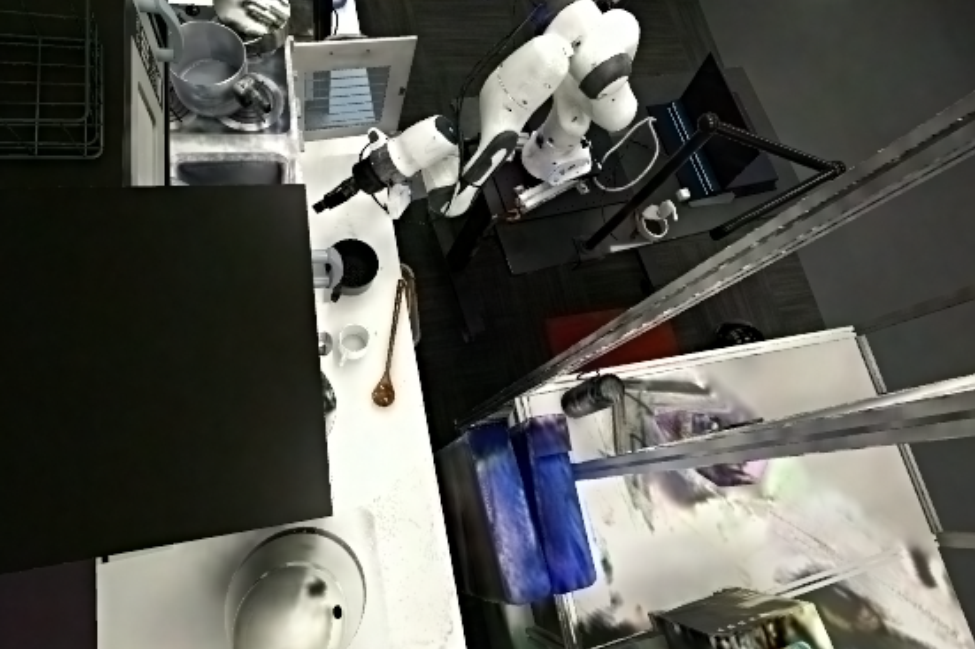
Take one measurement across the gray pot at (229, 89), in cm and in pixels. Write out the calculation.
Actual span ≈ 12.4 cm
Edges: (175, 90), (245, 59)
Apparent span = √((245 − 175)² + (90 − 59)²) = 77 px
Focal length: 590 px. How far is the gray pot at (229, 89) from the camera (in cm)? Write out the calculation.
Depth = focal length × actual span / apparent span = 590 × 12.4 / 77 = 95.0 cm
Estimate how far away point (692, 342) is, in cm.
271.8
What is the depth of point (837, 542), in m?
1.736
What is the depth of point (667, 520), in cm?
162.5
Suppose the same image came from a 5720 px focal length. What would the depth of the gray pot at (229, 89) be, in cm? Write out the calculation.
Depth = focal length × actual span / apparent span = 5720 × 12.4 / 77 = 921.1 cm
